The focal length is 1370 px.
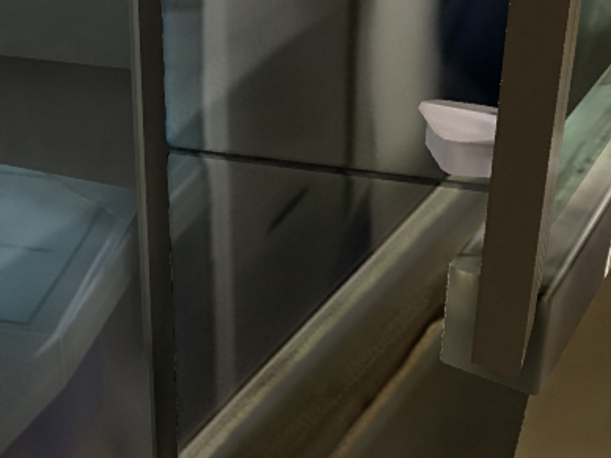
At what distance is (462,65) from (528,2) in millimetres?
455

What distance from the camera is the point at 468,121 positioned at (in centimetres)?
40.8

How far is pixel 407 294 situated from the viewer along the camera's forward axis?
2.666ft

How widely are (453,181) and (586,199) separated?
0.394m

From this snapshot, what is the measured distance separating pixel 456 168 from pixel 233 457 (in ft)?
1.766

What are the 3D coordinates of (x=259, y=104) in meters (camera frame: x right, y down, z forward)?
(-0.026, -0.070, 0.774)

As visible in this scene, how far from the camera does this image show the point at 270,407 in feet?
2.879

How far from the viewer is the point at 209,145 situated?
79.4 centimetres

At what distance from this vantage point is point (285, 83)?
0.764m

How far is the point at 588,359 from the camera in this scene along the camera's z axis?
1.878ft

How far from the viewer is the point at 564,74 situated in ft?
0.992

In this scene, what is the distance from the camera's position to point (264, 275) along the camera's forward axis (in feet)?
2.720

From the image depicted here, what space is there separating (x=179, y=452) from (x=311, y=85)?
11.44 inches

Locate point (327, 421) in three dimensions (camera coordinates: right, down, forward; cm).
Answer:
(1.4, 12.3, 87.3)

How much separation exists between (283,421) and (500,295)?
575mm

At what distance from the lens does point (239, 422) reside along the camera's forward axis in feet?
2.920

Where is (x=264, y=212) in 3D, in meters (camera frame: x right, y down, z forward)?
(-0.024, -0.010, 0.808)

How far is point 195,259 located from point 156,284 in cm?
6.7
